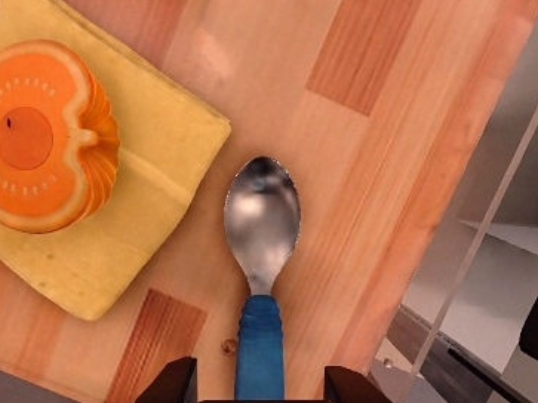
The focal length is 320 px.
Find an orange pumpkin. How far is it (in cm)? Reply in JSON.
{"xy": [21, 91], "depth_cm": 10.3}
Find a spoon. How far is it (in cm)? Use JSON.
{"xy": [263, 196], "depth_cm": 13.6}
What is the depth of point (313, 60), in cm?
13.5
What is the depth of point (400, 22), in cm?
13.3
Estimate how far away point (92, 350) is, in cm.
14.8
